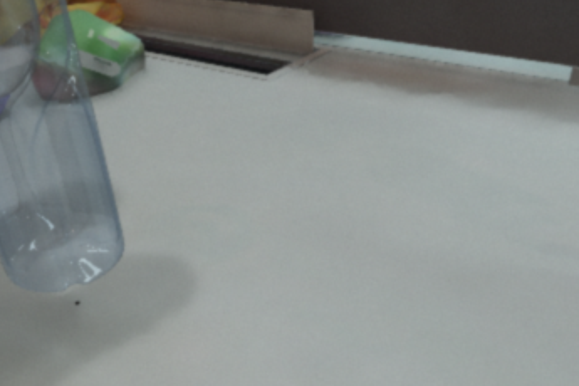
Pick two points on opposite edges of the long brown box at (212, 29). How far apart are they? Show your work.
Physical span: about 6.4 cm
Edge pixels: (210, 46), (216, 0)
Span in pixels = sqrt((216 - 210)^2 + (46 - 0)^2) = 46 px
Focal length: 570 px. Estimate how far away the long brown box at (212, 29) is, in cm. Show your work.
Distance from the camera = focal length * physical span / span in pixels = 570 * 6.4 / 46 = 79.3 cm
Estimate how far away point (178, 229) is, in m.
0.40
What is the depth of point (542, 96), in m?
0.59
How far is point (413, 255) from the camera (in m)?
0.37
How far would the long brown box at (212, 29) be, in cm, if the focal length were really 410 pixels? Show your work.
Distance from the camera = focal length * physical span / span in pixels = 410 * 6.4 / 46 = 57.0 cm
